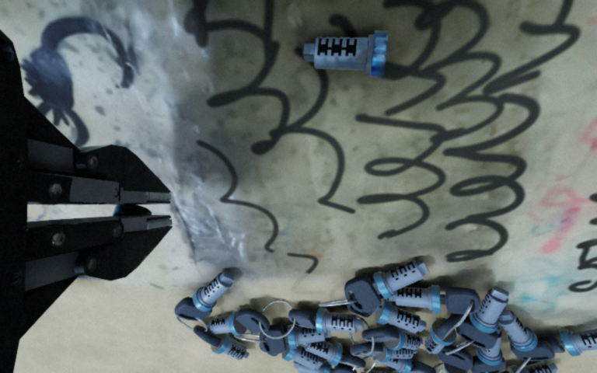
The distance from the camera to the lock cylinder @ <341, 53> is 13 centimeters.
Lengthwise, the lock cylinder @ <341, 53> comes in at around 3 centimeters.
